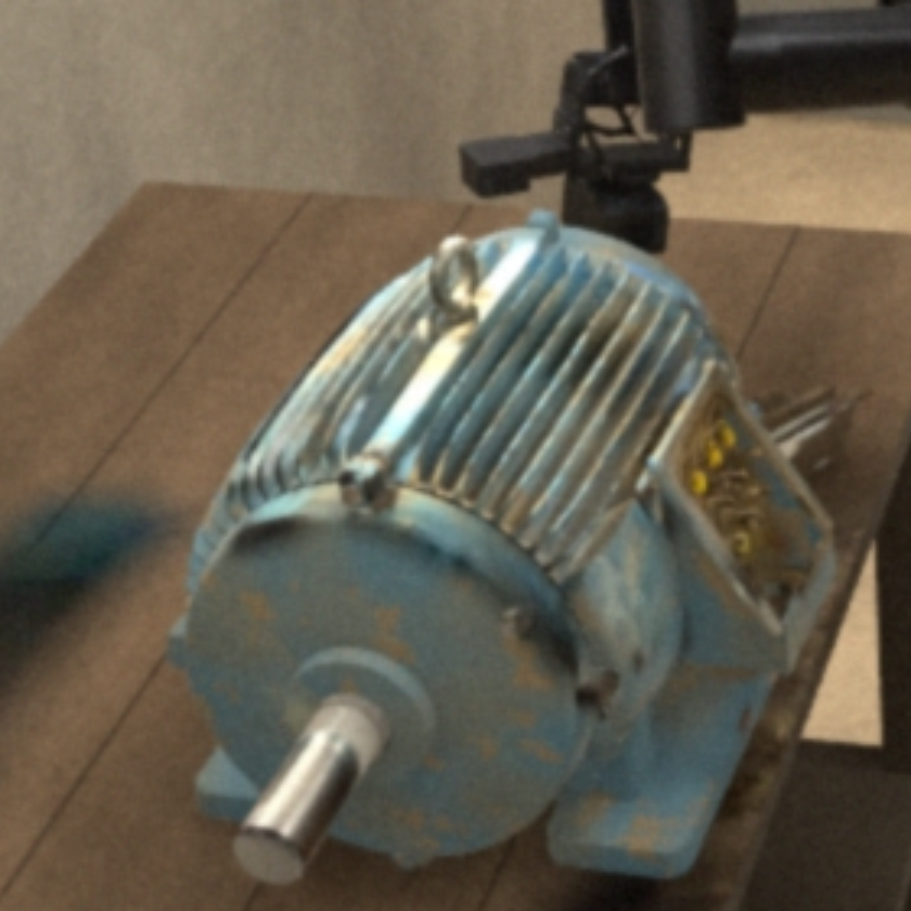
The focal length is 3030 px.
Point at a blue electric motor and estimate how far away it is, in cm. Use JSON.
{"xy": [499, 597], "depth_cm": 179.4}
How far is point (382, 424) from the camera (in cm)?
185.0
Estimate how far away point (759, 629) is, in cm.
191.9
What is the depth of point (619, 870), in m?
1.94
